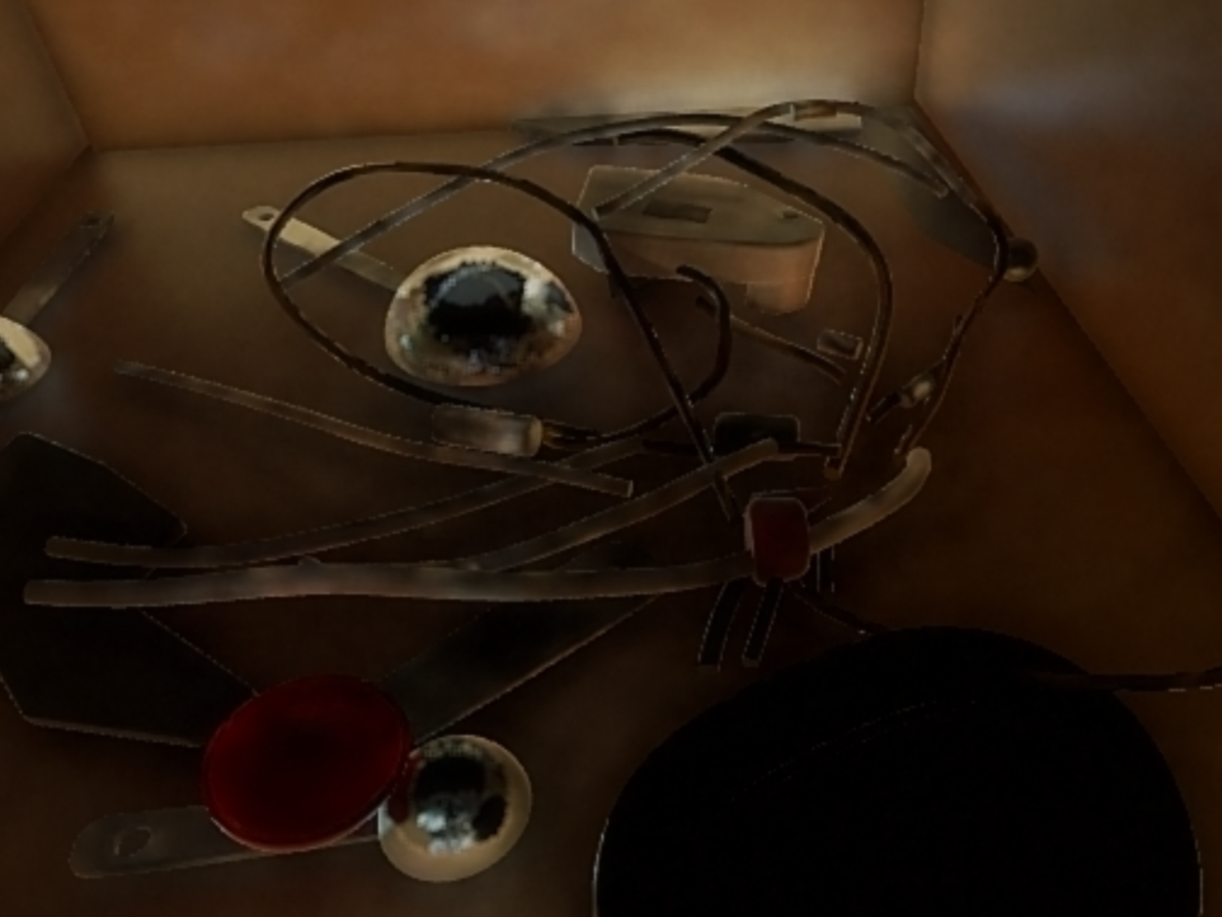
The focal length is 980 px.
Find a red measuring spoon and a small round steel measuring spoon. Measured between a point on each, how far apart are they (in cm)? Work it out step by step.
Red measuring spoon: at (326, 748), depth ≈ 12.7 cm
Small round steel measuring spoon: at (488, 811), depth ≈ 11.8 cm
Difference across the image ≈ 2.4 cm
Depth difference = 12.7 - 11.8 = 0.9 cm
Total distance = √(difference across the image² + depth difference²) = √(2.4² + 0.9²) = 2.6 cm
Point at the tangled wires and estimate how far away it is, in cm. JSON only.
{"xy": [488, 425], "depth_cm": 15.6}
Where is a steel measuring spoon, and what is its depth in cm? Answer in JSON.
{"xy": [490, 335], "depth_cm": 19.1}
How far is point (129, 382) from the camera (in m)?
0.20
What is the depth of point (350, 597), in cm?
15.3
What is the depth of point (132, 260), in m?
0.23
